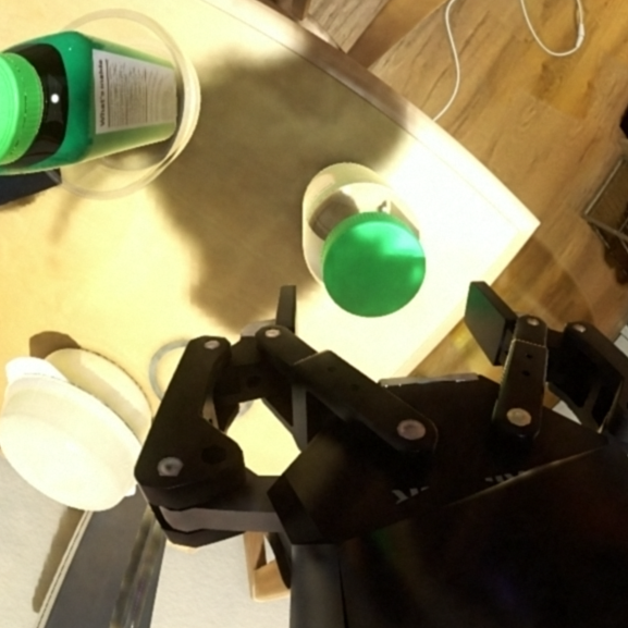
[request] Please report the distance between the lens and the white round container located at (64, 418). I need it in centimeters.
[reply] 32.6 centimeters
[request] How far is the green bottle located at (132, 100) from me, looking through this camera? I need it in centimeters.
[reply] 19.6 centimeters
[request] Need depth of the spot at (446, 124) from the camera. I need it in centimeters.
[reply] 99.3 centimeters
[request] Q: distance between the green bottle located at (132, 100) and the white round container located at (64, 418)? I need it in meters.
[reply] 0.312 meters
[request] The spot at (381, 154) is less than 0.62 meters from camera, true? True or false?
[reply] true
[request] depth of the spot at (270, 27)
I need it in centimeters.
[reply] 25.9 centimeters
